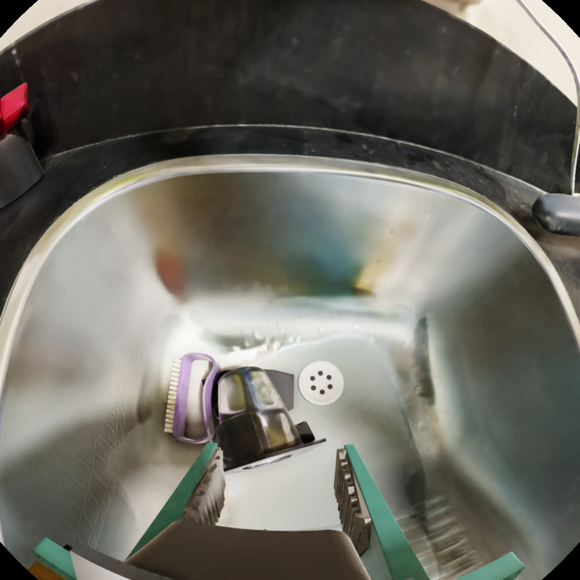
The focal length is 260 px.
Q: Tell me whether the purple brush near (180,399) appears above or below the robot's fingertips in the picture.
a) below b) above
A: b) above
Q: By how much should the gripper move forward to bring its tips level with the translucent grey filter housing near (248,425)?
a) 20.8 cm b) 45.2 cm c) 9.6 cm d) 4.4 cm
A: c) 9.6 cm
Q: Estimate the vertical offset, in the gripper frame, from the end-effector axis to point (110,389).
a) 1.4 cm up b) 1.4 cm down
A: b) 1.4 cm down
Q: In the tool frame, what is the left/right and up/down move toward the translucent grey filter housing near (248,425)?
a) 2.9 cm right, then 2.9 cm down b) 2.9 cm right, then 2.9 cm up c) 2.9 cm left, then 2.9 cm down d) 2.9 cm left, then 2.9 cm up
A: c) 2.9 cm left, then 2.9 cm down
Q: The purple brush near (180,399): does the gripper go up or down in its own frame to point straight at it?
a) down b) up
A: a) down
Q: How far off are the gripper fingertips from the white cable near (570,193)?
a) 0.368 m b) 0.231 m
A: a) 0.368 m
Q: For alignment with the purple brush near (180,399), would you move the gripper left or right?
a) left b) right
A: a) left
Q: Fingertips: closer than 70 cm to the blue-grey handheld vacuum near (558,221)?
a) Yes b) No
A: a) Yes
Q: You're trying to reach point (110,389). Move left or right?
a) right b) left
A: b) left
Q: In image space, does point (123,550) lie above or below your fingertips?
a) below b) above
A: a) below
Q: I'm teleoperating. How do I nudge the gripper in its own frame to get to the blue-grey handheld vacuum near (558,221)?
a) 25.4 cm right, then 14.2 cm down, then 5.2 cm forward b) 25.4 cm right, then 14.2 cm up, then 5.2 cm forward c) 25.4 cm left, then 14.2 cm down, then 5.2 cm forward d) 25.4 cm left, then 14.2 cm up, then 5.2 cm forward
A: b) 25.4 cm right, then 14.2 cm up, then 5.2 cm forward
